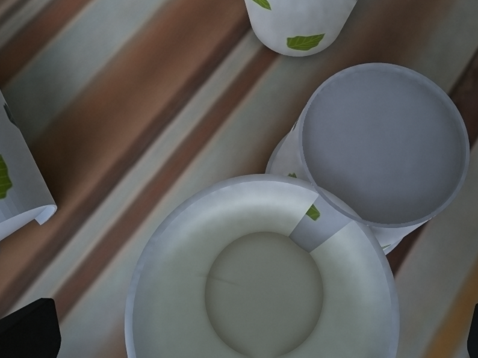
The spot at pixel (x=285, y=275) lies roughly 3.5 inches from the fingertips.
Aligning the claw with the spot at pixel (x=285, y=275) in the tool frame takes 0.3 inches right and 1.9 inches down.
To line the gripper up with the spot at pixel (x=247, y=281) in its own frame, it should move 0.4 inches left and 1.9 inches down.
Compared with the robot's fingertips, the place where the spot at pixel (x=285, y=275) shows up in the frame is higher.
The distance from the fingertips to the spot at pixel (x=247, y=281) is 3.5 inches.
